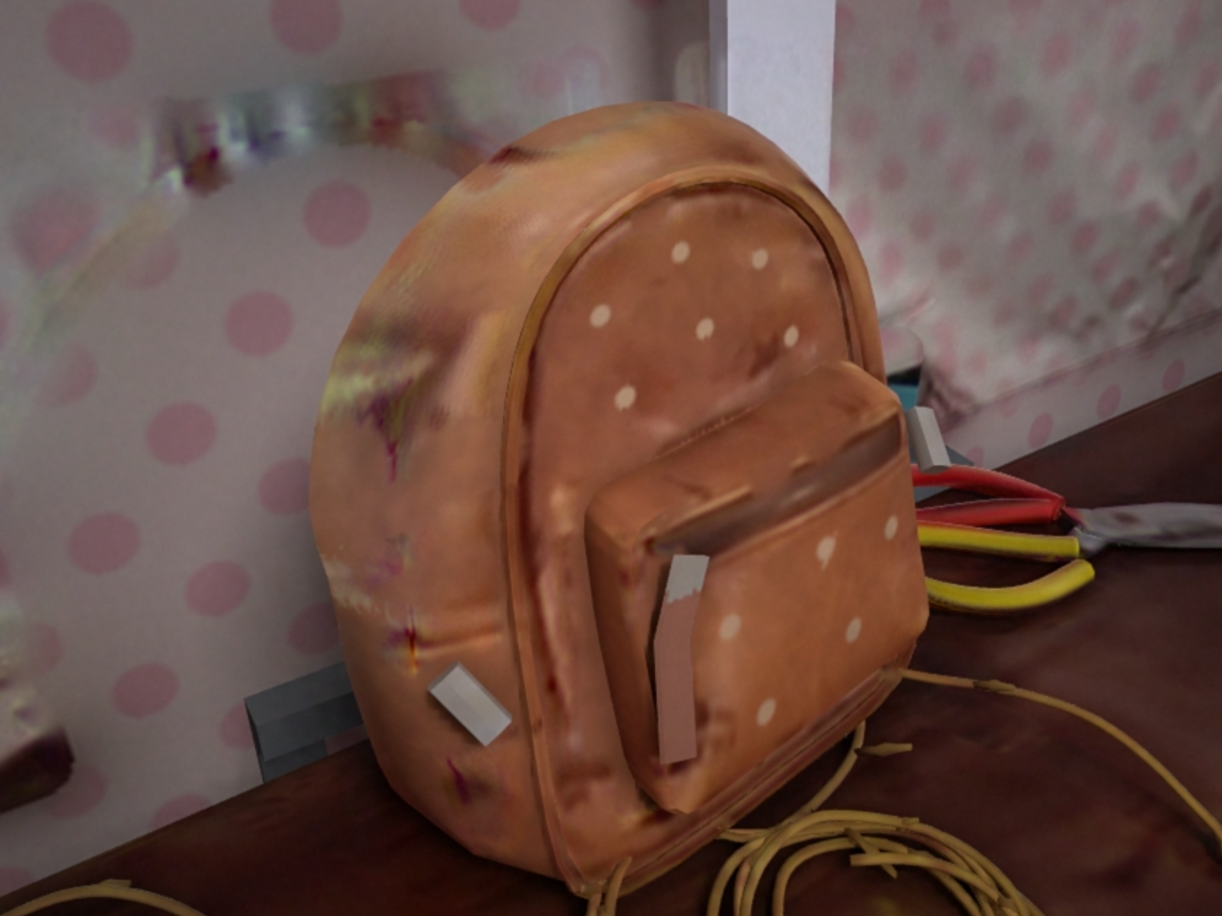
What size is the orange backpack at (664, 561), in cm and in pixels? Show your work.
Physical span: about 21.3 cm
Endpoints: (406, 234), (818, 757)
Span in pixels = sqrt((818 - 406)^2 + (757 - 234)^2) = 666 px
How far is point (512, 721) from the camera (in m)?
0.336
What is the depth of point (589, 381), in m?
0.332
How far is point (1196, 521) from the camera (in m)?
0.522
